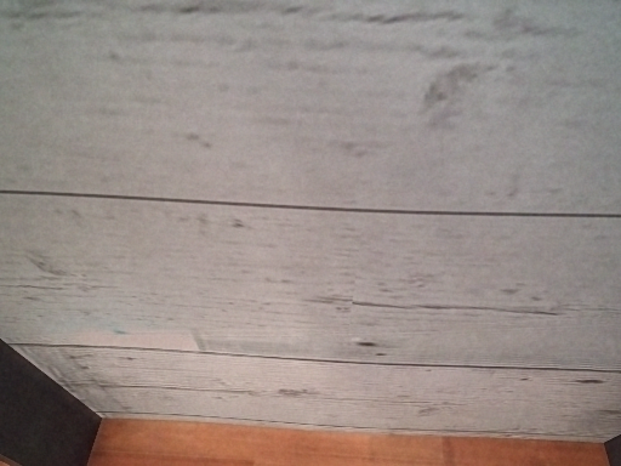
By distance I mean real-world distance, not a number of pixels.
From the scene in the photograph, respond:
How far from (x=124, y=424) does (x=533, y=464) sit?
0.845 ft

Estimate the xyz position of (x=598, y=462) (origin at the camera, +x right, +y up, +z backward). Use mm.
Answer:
(176, -141, -295)

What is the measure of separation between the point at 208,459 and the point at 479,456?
168 mm

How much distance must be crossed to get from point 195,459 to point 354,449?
99 millimetres

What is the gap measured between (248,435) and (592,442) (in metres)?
0.22

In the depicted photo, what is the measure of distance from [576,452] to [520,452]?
3.4 cm

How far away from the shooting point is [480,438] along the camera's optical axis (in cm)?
30.4

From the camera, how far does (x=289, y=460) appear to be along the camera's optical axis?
297 mm

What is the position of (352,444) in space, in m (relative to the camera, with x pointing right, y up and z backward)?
(0.026, -0.133, -0.302)

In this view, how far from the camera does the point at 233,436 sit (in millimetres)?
306

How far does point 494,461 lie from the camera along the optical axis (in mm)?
296

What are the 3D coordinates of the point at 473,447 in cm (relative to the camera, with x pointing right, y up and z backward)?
(10.2, -13.4, -30.1)

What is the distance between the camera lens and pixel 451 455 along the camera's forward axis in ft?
0.98

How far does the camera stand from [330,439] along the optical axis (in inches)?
11.97

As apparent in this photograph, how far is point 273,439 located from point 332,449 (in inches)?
1.49

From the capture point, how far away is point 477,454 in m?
0.30

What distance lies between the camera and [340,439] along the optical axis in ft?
1.00

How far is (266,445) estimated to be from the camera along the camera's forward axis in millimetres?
302
